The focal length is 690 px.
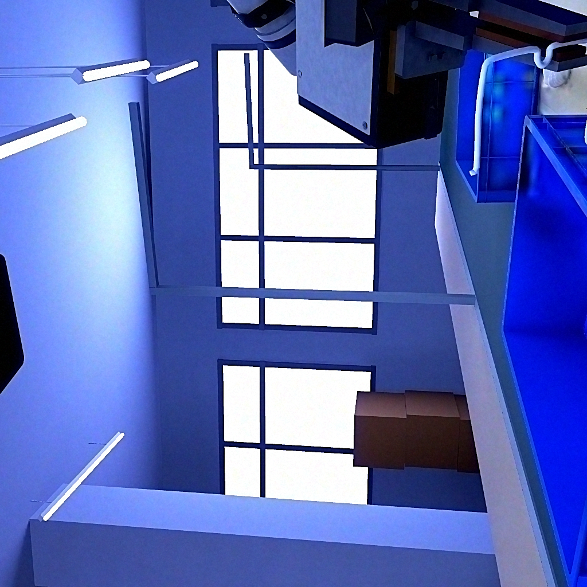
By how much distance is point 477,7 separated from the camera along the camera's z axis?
0.287 metres

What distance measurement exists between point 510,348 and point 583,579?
46.3 cm

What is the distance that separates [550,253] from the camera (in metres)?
1.107

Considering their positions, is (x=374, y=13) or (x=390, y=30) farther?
(x=390, y=30)

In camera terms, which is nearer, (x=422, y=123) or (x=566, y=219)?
(x=422, y=123)

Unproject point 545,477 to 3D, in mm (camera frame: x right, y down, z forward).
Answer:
(315, 229, 867)

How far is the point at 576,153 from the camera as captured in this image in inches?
33.99

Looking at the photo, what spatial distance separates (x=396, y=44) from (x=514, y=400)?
1.614m

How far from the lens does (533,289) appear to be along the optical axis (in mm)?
1140

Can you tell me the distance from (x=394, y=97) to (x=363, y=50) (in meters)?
0.027

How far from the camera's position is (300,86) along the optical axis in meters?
0.409

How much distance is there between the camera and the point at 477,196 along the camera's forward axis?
1679mm

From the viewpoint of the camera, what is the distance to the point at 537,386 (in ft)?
3.392

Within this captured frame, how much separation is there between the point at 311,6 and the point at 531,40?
142 mm

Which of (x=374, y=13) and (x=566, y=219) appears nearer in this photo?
(x=374, y=13)

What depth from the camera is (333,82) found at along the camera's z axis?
376mm

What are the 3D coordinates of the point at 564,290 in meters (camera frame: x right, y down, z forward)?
(0.443, -0.005, 1.134)

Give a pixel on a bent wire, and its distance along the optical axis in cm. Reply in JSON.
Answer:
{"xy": [531, 49], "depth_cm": 25.3}
